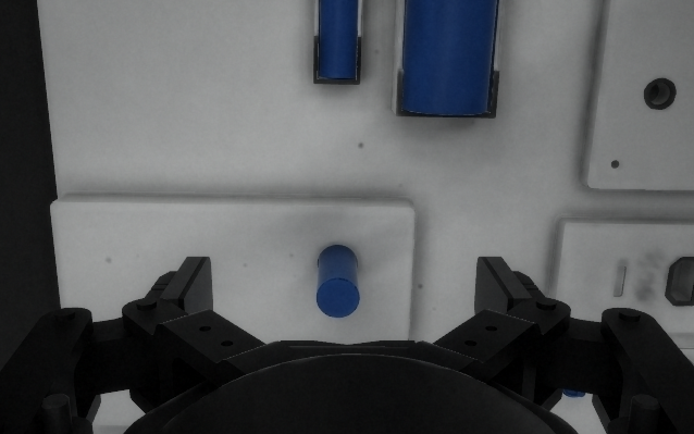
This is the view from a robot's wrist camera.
Operator: Range to the thin blue rod at (342, 34)? (Unit: millimetres) Digits only.
Robot: 243
Operator: Give me the depth of the spot at pixel (285, 152). (Unit: millimetres) Digits only.
Robot: 271
Operator: For this image, is the large blue cylinder at (455, 56) less than 180mm away from the camera?
Robot: No
Operator: What distance is the blue short cylinder at (337, 273) from the camera at? (Unit: millimetres) Digits only.
Robot: 239
Operator: Give an estimate of the distance between the spot at pixel (285, 152) and the large blue cylinder at (455, 56). (Unit: millimetres) Digits only.
Robot: 83
Operator: what is distance of the spot at pixel (379, 264) to the camera
(Unit: millimetres) Digits only.
Robot: 272
Operator: What's farther from the viewpoint: the spot at pixel (400, 226) or the spot at pixel (628, 394)?
Robot: spot at pixel (400, 226)
Operator: distance from camera to the spot at pixel (503, 85)? (Unit: millimetres) Digits only.
Robot: 265
